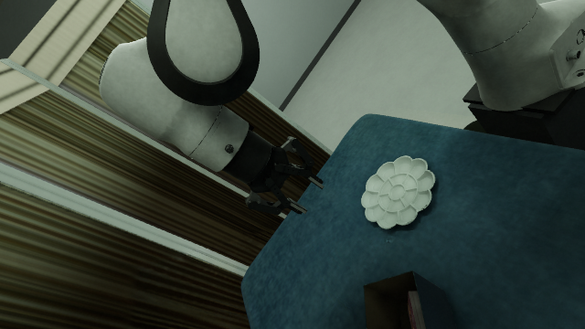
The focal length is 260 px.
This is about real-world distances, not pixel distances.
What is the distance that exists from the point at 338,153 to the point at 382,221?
322mm

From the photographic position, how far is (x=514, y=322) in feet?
1.108

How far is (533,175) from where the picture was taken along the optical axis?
40.7 centimetres

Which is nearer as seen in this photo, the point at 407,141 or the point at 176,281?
the point at 407,141

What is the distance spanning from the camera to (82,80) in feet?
3.497

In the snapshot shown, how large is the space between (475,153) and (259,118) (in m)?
1.096

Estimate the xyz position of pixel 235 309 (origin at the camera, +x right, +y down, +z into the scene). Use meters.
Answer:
(-0.208, 0.527, 0.946)

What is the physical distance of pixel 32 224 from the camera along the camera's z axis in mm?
696

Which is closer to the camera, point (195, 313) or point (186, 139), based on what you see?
point (186, 139)

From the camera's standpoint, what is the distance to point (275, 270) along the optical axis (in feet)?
2.551

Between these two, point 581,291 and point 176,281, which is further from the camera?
point 176,281

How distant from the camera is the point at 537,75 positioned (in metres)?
0.424

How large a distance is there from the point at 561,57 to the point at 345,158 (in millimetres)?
499

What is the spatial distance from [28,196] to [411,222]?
0.994 m

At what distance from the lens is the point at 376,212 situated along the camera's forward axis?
1.977 feet

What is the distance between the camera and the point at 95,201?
2.720 feet

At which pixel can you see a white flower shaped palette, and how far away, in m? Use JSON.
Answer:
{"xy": [394, 181], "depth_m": 0.610}

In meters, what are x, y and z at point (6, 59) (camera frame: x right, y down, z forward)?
(-1.040, -0.381, 0.947)
